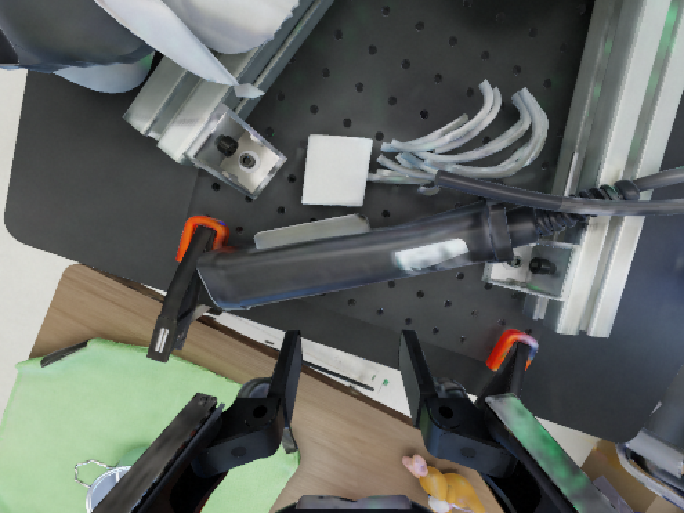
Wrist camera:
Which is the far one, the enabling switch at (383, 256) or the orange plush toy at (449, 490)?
Comparing the orange plush toy at (449, 490) and the enabling switch at (383, 256), the more distant object is the orange plush toy.
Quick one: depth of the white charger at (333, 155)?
From the look of it, the white charger at (333, 155) is 18.3 centimeters from the camera.
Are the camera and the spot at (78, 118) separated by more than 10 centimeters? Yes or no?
Yes.
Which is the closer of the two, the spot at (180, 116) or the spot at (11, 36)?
Between the spot at (180, 116) and the spot at (11, 36), the lens is nearest to the spot at (11, 36).
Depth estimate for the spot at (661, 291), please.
The depth at the spot at (661, 291) is 24.1 centimeters.
